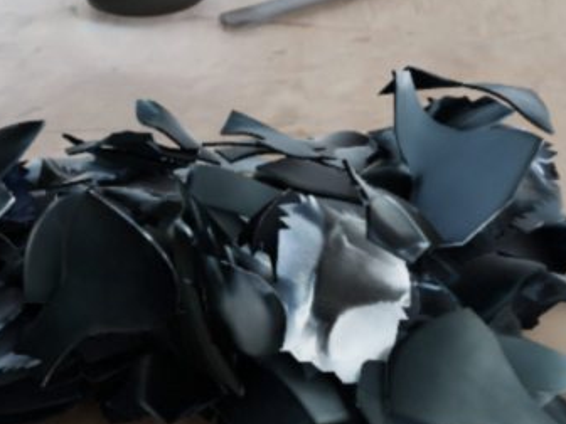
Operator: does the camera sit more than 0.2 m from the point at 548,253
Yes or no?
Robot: yes
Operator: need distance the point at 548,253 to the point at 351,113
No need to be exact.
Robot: about 0.21 m
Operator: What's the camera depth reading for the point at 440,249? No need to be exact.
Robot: about 0.39 m
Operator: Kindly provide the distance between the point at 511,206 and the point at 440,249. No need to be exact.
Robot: about 0.03 m
